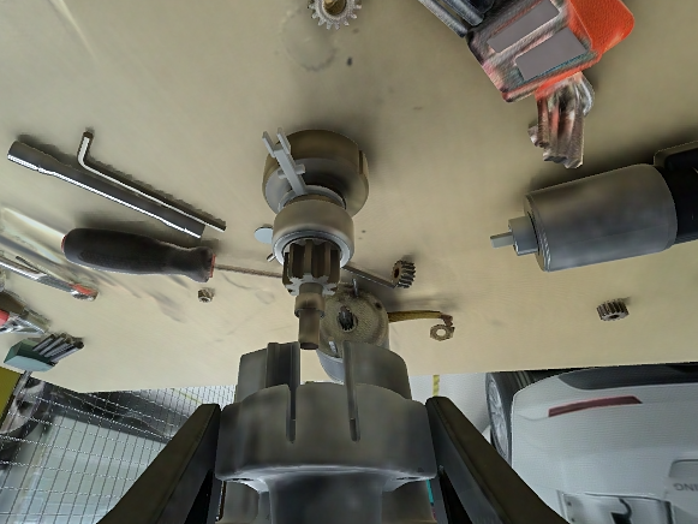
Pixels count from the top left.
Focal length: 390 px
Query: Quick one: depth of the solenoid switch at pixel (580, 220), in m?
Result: Close to 0.222 meters.
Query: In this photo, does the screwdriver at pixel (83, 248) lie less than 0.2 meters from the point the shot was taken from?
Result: No.
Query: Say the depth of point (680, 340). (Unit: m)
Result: It's about 0.458 meters away.
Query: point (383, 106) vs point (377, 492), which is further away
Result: Looks like point (383, 106).
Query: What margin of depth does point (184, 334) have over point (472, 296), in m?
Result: Roughly 0.074 meters farther from the camera.
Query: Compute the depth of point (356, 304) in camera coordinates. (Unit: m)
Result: Roughly 0.337 meters.
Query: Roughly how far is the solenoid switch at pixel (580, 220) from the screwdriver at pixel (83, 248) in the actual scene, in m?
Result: 0.311 meters
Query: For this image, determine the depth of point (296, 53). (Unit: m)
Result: It's about 0.173 meters away.
